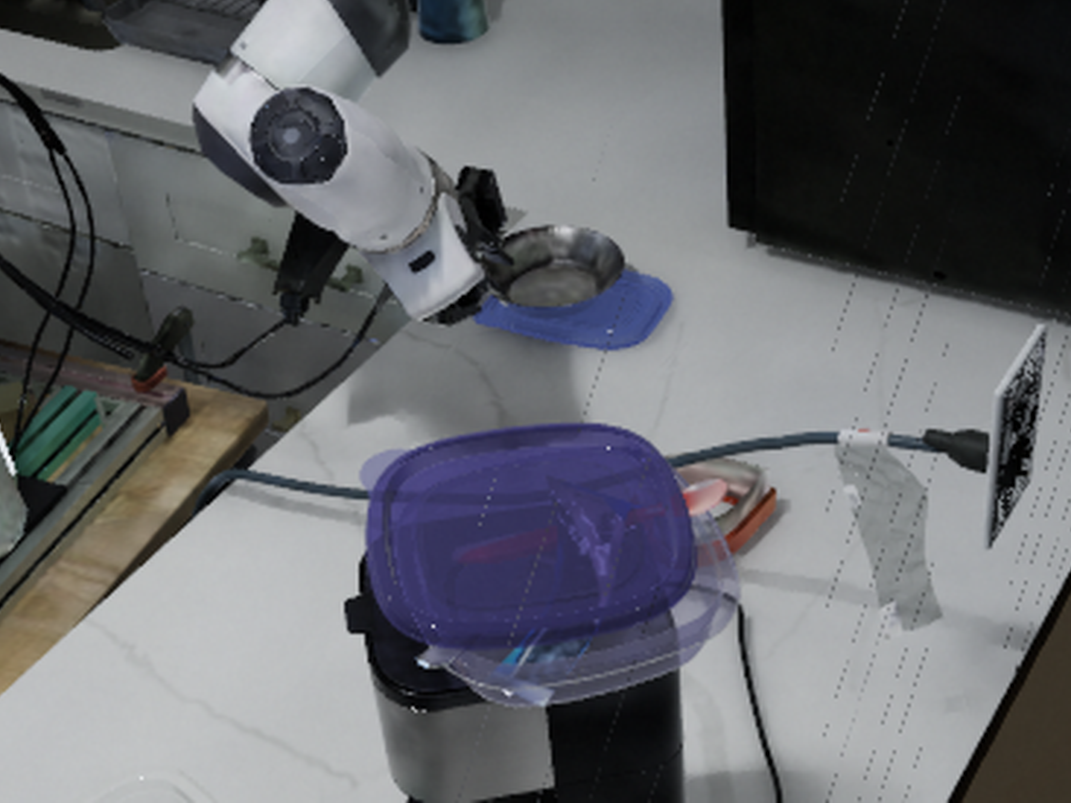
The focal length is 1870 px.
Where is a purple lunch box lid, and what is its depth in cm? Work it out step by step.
Pixel: (424, 550)
Edges: (367, 562), (688, 509)
Span in pixels = sqrt((688 - 367)^2 + (562 - 509)^2) = 325 px
Actual span: about 17.1 cm
Distance from the camera = focal length * actual span / span in pixels = 1870 * 17.1 / 325 = 98.4 cm
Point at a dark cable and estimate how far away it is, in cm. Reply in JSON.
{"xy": [725, 448], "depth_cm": 126.6}
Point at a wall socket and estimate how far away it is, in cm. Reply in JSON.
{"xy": [996, 509], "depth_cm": 112.5}
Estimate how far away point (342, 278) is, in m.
2.02
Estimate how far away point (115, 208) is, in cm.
218.3
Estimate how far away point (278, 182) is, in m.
1.27
